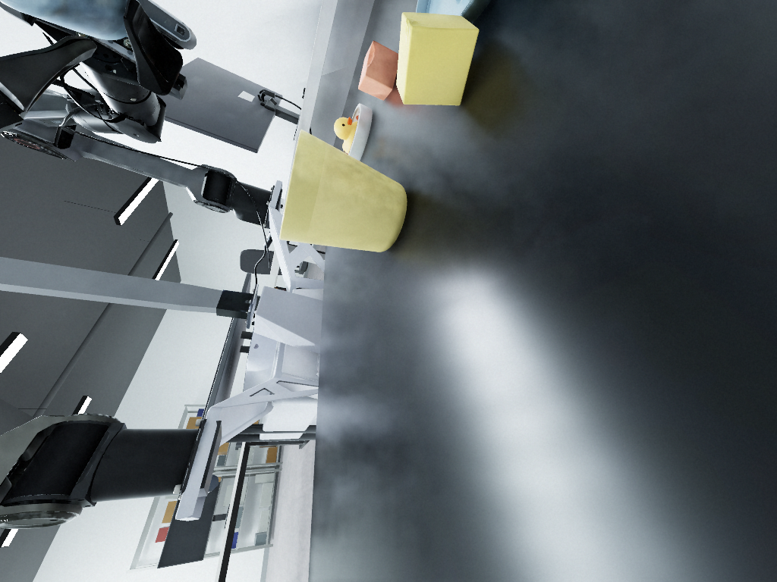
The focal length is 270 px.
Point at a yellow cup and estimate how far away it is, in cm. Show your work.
Position in the image: (325, 201)
Endpoints: (289, 184), (406, 207)
Size in the image = sqrt((406 - 289)^2 + (207 - 184)^2) = 119 px
Real size: about 8.1 cm
Distance = focal length * real size / size in the image = 270 * 8.1 / 119 = 18.4 cm
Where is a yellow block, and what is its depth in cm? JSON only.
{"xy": [431, 35], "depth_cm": 13.2}
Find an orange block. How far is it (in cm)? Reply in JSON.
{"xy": [385, 67], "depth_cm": 29.0}
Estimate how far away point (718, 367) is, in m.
0.051
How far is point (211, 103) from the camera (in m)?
0.819
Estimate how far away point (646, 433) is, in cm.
5.9
